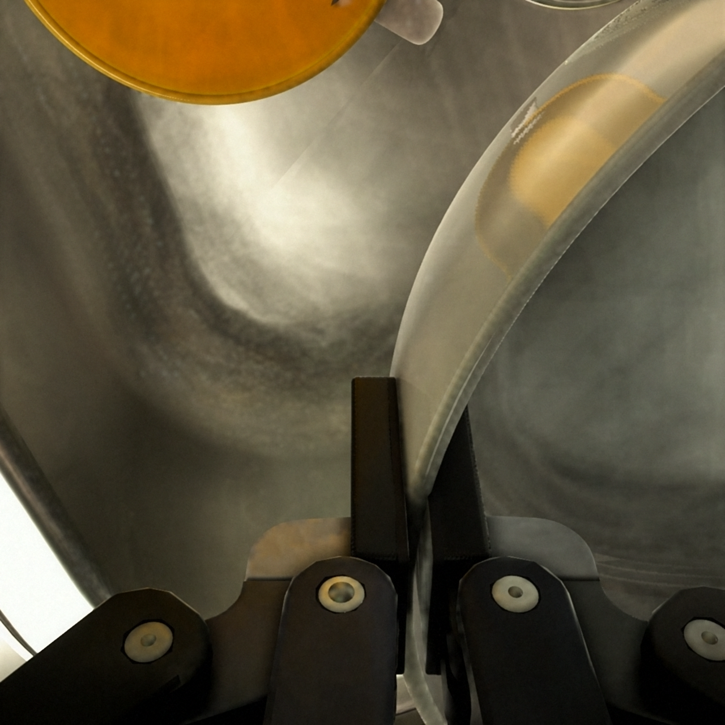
depth check: point (506,277) beyond point (529,116)?
A. No
B. Yes
A.
Which is the far one, point (686,73) or point (73,503)?
A. point (686,73)
B. point (73,503)
B.
depth from camera for point (625,460)
A. 0.057 metres
B. 0.190 metres
C. 0.104 metres
D. 0.347 metres
B.
Compare the depth of point (170,315) and point (82,550). Which is farther?
A. point (170,315)
B. point (82,550)
A.
